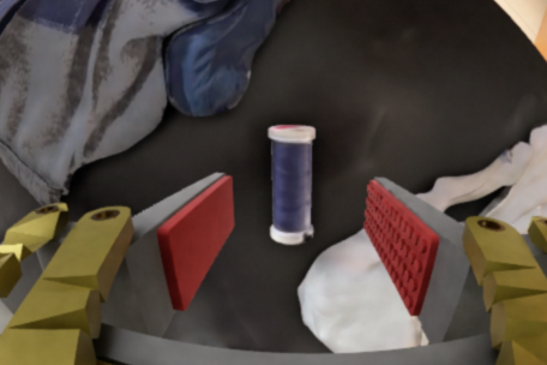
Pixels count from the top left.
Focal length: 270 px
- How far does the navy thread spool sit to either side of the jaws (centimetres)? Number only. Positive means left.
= +0.5
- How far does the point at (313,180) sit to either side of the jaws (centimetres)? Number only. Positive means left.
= -0.8
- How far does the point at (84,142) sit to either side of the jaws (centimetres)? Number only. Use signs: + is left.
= +13.2
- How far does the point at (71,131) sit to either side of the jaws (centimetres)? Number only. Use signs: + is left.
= +14.7
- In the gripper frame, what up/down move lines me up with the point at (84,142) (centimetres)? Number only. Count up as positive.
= +3.0
